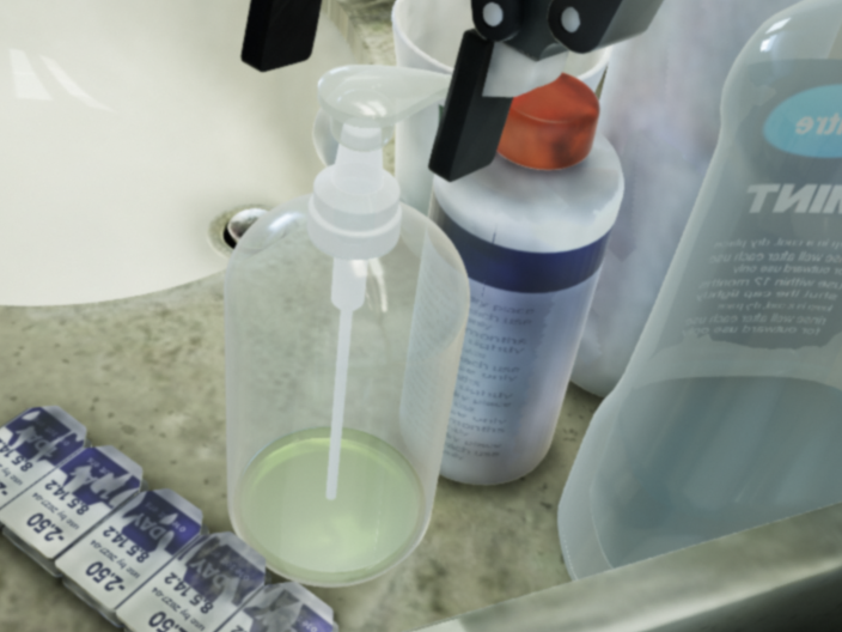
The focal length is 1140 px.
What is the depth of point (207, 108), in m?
0.81
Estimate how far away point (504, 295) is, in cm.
36.5
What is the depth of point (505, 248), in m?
0.35
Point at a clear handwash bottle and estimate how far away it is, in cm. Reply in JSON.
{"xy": [294, 333], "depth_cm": 31.1}
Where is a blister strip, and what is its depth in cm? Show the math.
Pixel: (219, 575)
Endpoints: (99, 603), (180, 496)
Span in the image = √((180 − 99)² + (603 − 496)²) = 134 px
True span ≈ 4.7 cm
Distance = focal length × true span ÷ span in the image = 1140 × 4.7 ÷ 134 = 40.0 cm
